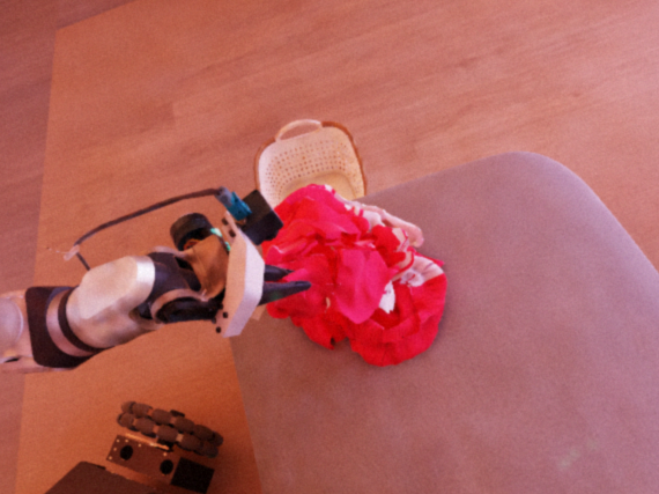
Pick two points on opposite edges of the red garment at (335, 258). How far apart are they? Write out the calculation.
Real span ≈ 18.2 cm
Edges: (262, 248), (409, 270)
Apparent span = √((409 - 262)² + (270 - 248)²) = 149 px
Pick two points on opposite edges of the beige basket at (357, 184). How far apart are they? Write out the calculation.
Real span ≈ 24.6 cm
Edges: (253, 166), (361, 156)
Apparent span = √((361 - 253)² + (166 - 156)²) = 108 px
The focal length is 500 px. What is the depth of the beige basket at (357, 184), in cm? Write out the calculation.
Depth = focal length · real span / apparent span = 500 · 24.6 / 108 = 113.9 cm
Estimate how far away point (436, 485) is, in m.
0.540
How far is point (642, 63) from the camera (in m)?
1.196
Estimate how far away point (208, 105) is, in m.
1.510
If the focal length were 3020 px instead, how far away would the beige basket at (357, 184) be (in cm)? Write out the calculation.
Depth = focal length · real span / apparent span = 3020 · 24.6 / 108 = 687.9 cm
